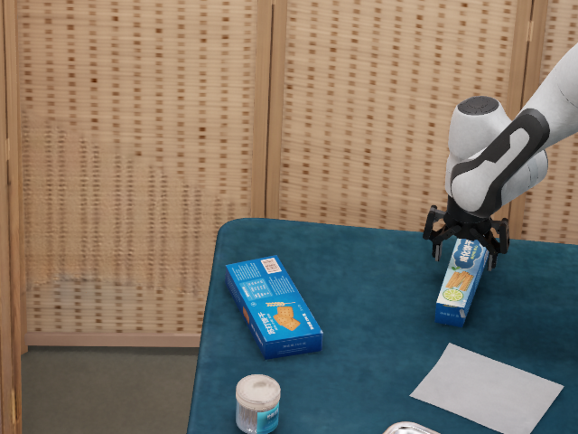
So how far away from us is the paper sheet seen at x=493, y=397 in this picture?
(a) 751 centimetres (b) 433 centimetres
b
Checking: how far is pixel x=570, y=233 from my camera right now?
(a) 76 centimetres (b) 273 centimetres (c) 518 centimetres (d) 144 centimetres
c
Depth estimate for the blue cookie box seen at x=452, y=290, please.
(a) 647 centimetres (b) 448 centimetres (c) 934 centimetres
b
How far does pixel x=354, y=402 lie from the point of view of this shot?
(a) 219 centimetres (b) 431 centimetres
b
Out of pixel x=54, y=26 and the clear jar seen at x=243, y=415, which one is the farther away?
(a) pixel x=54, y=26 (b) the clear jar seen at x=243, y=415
a
